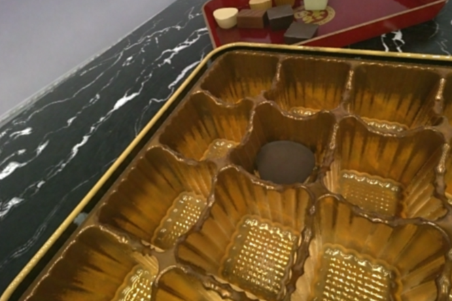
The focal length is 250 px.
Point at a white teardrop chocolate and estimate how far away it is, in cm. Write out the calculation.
Location: (228, 22)
Edge pixels: (214, 18), (236, 18)
Apparent size = 236 - 214 = 22 px
Physical size ≈ 2.6 cm
Distance = focal length · physical size / apparent size = 250 · 2.6 / 22 = 29.5 cm
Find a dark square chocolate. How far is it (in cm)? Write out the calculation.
Location: (283, 18)
Edge pixels: (269, 20), (294, 15)
Apparent size = √((294 - 269)² + (20 - 15)²) = 25 px
Physical size ≈ 2.7 cm
Distance = focal length · physical size / apparent size = 250 · 2.7 / 25 = 27.0 cm
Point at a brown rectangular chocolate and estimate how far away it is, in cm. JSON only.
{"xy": [242, 18], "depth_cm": 29.7}
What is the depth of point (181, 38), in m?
0.326
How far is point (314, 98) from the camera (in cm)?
17.4
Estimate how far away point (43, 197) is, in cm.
19.0
